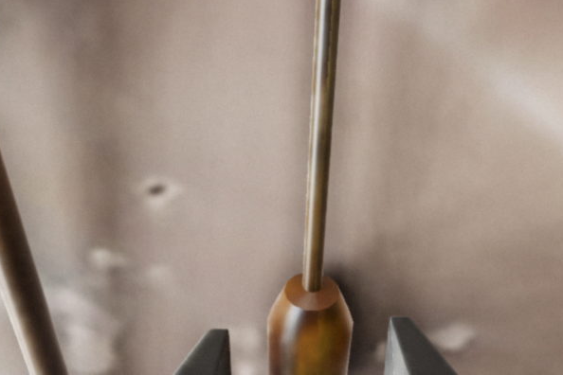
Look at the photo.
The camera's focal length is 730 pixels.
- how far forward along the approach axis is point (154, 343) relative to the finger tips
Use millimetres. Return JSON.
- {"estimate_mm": 7}
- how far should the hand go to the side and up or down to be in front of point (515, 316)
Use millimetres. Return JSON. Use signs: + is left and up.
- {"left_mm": -33, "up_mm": 2}
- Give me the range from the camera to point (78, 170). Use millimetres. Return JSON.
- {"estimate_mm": 103}
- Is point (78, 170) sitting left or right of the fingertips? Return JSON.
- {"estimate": "left"}
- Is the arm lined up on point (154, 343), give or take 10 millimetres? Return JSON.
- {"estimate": false}
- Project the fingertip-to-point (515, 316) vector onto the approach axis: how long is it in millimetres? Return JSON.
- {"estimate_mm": 6}
